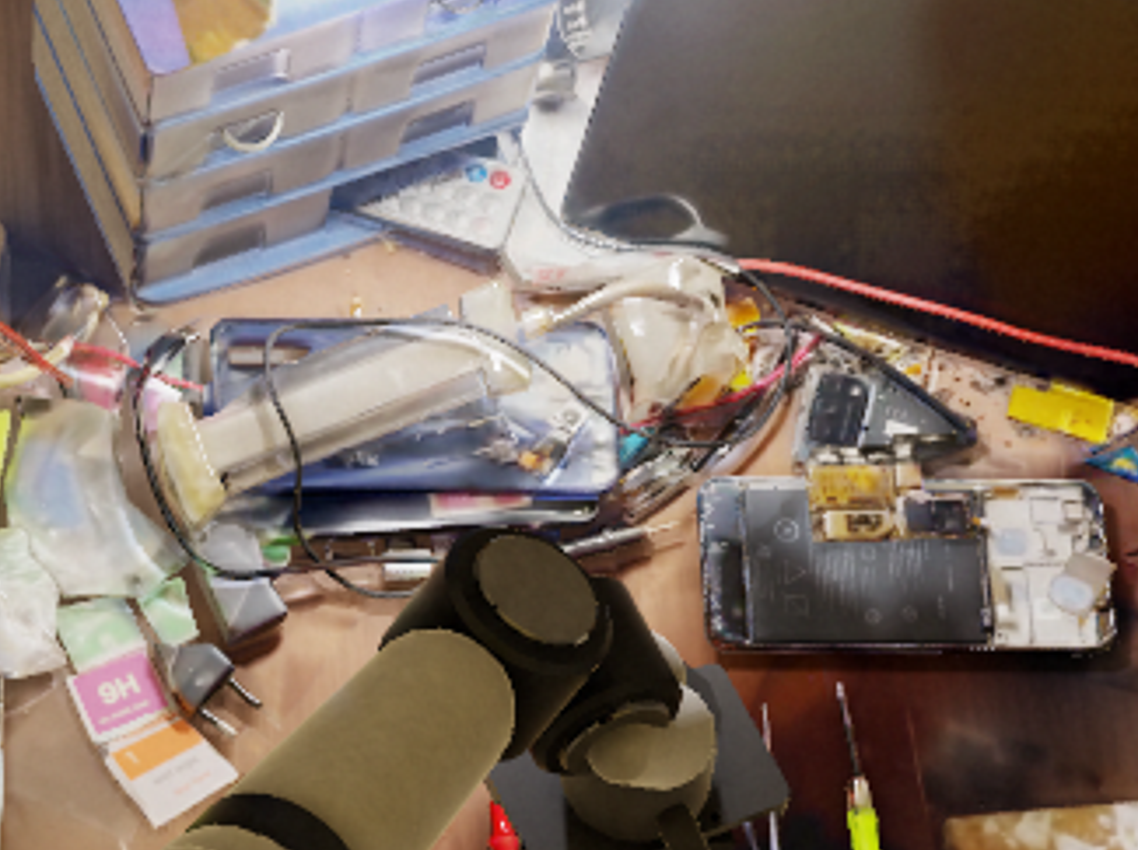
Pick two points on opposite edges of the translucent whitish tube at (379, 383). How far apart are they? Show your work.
Real size ≈ 9.4 cm
Edges: (287, 415), (501, 342)
Apparent size = √((501 − 287)² + (415 − 342)²) = 226 px
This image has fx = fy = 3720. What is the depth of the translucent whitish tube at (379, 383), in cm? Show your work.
Depth = focal length × real size / apparent size = 3720 × 9.4 / 226 = 154.7 cm
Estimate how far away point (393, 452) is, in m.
1.586
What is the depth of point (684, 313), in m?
1.595
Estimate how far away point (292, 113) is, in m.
1.513
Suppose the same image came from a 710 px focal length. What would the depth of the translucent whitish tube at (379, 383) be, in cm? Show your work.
Depth = focal length × real size / apparent size = 710 × 9.4 / 226 = 29.5 cm
